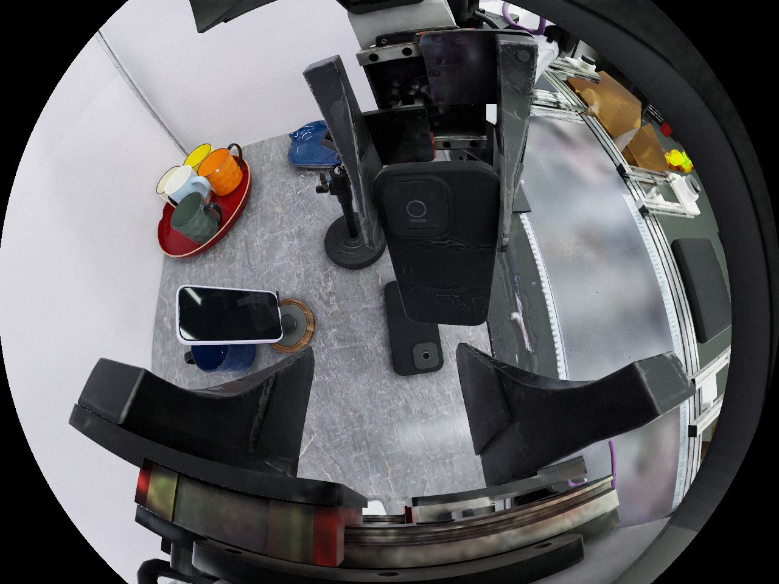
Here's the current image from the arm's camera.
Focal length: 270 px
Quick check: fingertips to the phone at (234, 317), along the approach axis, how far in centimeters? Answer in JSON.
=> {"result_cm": 12.3}
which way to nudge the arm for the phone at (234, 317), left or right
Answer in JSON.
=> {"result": "left"}
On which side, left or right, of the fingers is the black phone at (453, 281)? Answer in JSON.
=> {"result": "right"}
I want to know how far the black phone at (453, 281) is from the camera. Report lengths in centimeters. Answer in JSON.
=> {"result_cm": 19.8}
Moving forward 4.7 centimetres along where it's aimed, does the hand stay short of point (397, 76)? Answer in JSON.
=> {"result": true}
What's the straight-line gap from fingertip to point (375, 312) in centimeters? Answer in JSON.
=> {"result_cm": 29.3}
